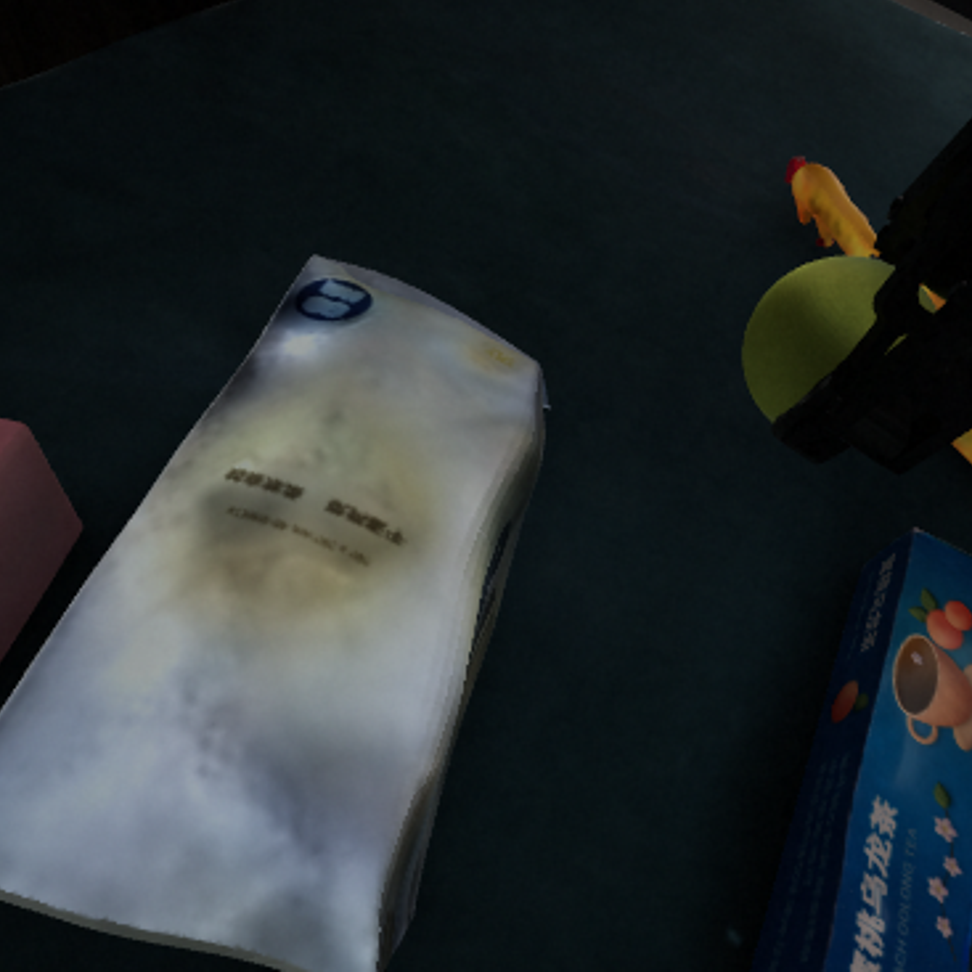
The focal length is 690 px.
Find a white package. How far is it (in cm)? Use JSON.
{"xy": [358, 570], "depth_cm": 18.4}
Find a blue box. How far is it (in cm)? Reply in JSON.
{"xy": [928, 795], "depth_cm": 25.9}
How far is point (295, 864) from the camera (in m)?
0.150
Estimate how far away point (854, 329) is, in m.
0.211
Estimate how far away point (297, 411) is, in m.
0.210
